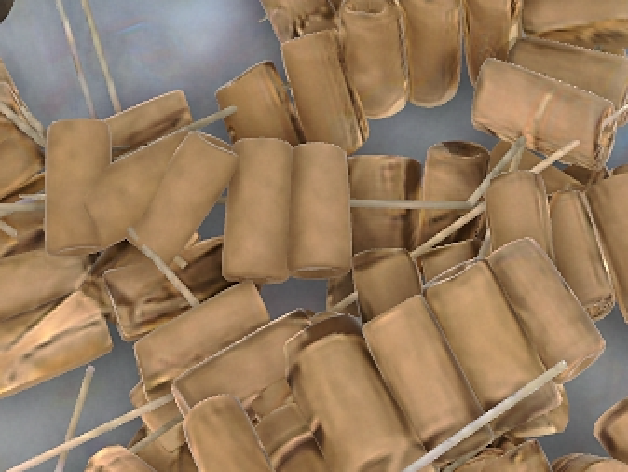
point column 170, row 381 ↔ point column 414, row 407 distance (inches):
3
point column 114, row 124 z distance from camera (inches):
26
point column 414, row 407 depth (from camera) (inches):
23
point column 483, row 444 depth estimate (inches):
23
